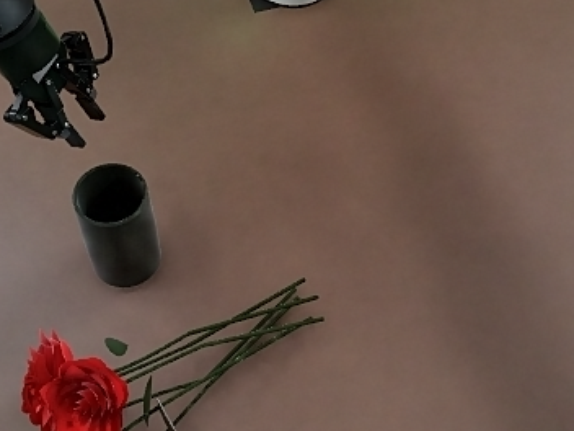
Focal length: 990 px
In the real scene, the dark vase at [108, 190] and the spot at pixel [141, 404] are separated by 0.27 m, point to point.
The z-distance from the camera to the dark vase at [108, 190] is 1.28 m.
The camera sees the spot at pixel [393, 2] at a depth of 1.60 m.
